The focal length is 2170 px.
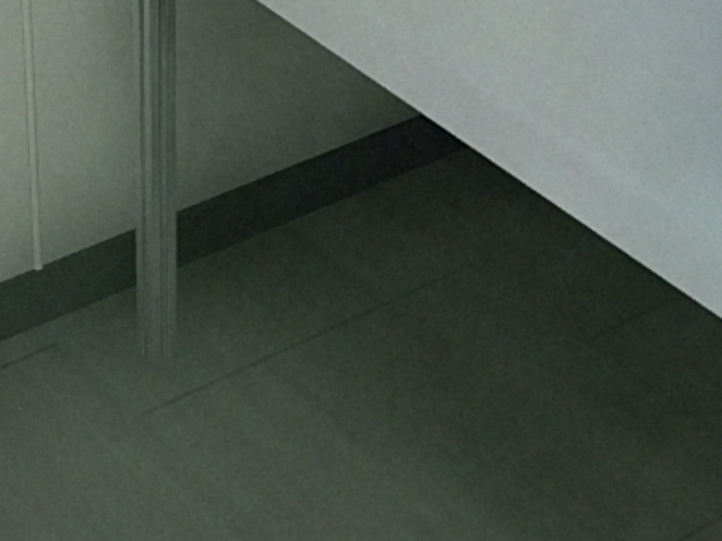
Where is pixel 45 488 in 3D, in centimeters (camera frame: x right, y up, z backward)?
(-40.1, -27.7, -276.0)

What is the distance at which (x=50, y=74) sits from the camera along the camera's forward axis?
283.9 centimetres

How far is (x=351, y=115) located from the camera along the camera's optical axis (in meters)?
3.266

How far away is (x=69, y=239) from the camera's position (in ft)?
9.866

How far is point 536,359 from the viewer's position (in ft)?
9.930

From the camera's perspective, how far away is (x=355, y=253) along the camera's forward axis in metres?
3.212

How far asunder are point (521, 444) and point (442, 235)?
1.597ft

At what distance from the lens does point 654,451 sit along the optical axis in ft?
9.439

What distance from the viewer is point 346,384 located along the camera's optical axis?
296.0cm

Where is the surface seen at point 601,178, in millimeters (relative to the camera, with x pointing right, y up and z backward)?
(224, 86, -2029)

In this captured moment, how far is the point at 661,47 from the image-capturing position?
1.902 m

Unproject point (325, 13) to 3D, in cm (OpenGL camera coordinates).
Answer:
(-3.7, 27.3, -230.3)

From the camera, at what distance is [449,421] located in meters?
2.906
